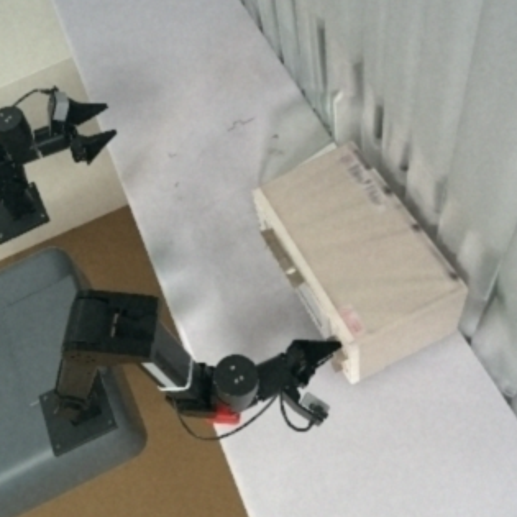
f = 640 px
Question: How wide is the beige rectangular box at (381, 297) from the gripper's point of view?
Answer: 264 millimeters.

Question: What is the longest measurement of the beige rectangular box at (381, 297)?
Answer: 385 millimeters.

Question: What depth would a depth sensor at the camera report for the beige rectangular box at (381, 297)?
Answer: 1015 millimeters.

